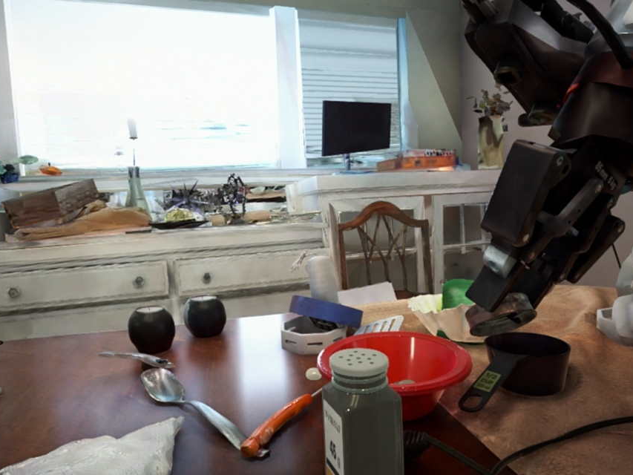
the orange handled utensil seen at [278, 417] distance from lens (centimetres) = 39
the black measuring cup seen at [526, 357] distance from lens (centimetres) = 42
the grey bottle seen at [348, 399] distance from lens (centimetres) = 27
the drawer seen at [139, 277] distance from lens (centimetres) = 168
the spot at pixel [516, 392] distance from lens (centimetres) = 44
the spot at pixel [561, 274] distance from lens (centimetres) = 31
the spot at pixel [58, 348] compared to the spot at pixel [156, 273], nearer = spot at pixel [58, 348]
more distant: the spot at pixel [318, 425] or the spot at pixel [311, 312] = spot at pixel [311, 312]
